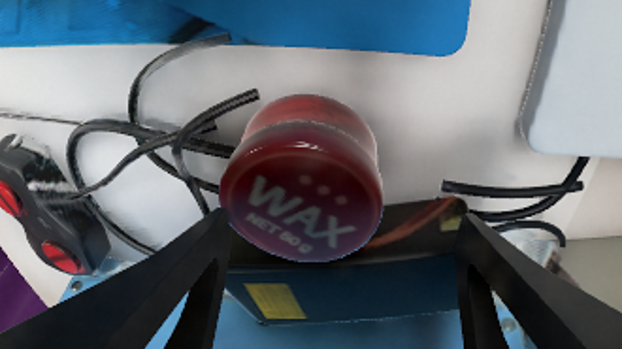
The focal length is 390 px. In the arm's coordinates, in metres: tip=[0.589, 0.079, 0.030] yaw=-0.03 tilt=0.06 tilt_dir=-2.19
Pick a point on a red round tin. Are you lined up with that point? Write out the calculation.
Red round tin: pixel (330, 117)
Spot straight below the gripper: (345, 202)
Error right in the picture ≈ -0.007 m
Error up in the picture ≈ 0.019 m
Picture right, in the arm's axes = (cos(yaw), sin(yaw)) = (cos(-0.03), sin(-0.03)) = (1.000, -0.030)
Picture up, in the arm's axes = (-sin(yaw), cos(yaw)) = (0.030, 1.000)
Move = error right * picture right + error up * picture up = -0.007 * (1.000, -0.030) + 0.019 * (0.030, 1.000) = (-0.006, 0.019) m
Target = tip + move = (0.589, 0.079) + (-0.006, 0.019) = (0.583, 0.098) m
Distance to move = sqrt((-0.006)^2 + 0.019^2) = 0.01992 m
Lined up (within 0.02 m)? 0.01992 < 0.02, so yes
